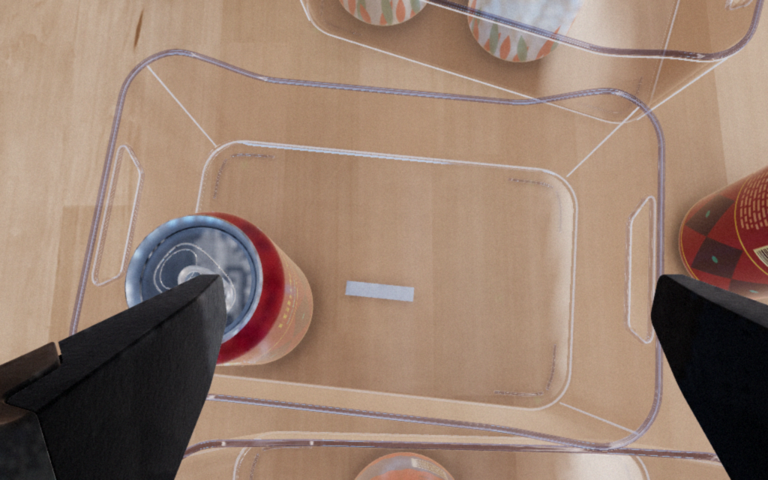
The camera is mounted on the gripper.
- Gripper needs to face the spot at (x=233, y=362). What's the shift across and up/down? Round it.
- left by 8 centimeters / down by 10 centimeters
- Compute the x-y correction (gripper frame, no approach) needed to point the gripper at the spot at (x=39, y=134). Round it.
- left by 23 centimeters / down by 3 centimeters
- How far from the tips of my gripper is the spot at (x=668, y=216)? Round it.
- 30 centimeters
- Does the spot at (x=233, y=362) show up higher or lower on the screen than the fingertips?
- lower
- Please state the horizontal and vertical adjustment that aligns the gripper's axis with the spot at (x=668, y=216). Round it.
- right by 17 centimeters / down by 8 centimeters
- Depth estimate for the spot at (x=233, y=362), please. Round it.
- 25 centimeters
